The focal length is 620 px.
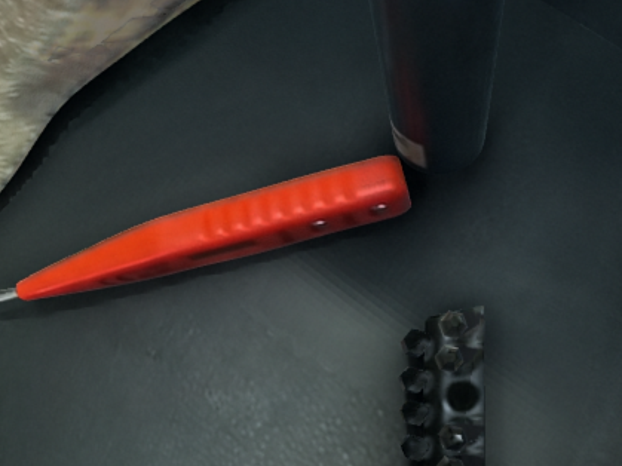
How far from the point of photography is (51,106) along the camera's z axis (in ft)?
0.61

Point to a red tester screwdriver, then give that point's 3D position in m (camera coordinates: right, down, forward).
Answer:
(334, 204), at (0.006, -0.007, 0.146)

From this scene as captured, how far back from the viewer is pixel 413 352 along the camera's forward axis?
13.9 cm

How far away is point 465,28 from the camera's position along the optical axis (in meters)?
0.10

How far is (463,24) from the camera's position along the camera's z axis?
96 millimetres

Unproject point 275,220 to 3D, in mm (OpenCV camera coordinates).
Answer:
(-9, -3, 149)

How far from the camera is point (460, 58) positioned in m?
0.11

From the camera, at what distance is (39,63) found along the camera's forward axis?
0.17 metres

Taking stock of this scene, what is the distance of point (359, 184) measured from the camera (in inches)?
5.71

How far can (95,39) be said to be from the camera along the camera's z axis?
17.1 centimetres

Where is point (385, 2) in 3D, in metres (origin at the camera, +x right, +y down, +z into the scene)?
(0.011, -0.038, 0.095)
